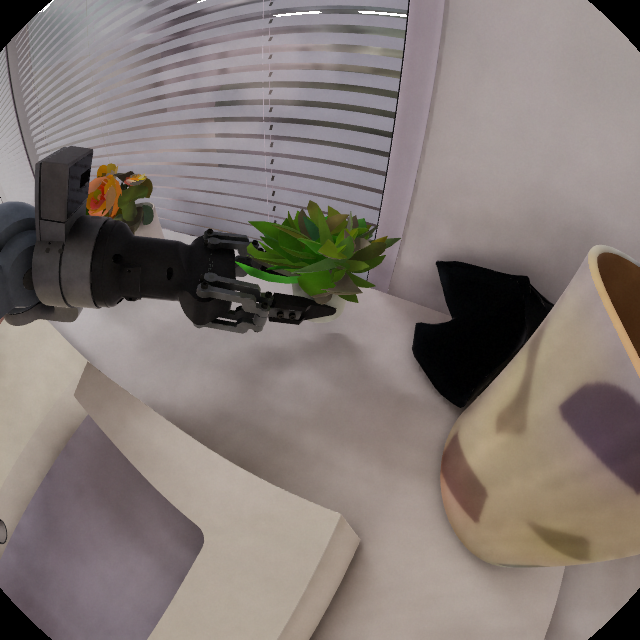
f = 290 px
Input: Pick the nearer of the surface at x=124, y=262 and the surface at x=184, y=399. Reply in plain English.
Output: Out of the surface at x=124, y=262 and the surface at x=184, y=399, closest to the camera is the surface at x=124, y=262.
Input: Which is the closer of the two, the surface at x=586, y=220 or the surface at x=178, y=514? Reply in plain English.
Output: Comparing the surface at x=586, y=220 with the surface at x=178, y=514, the nearer to the camera is the surface at x=178, y=514.
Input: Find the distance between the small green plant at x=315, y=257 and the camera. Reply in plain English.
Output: The small green plant at x=315, y=257 sits 8.6in from the camera.
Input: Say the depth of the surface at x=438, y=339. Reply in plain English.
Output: The surface at x=438, y=339 has a depth from the camera of 10.2in.
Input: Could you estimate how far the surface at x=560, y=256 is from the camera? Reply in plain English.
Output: The depth of the surface at x=560, y=256 is 8.9in.
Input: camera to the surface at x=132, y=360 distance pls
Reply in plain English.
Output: The distance between the camera and the surface at x=132, y=360 comes out to 10.4in.
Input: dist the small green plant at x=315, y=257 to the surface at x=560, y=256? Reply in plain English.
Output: The vector from the small green plant at x=315, y=257 to the surface at x=560, y=256 has a length of 10.3in.
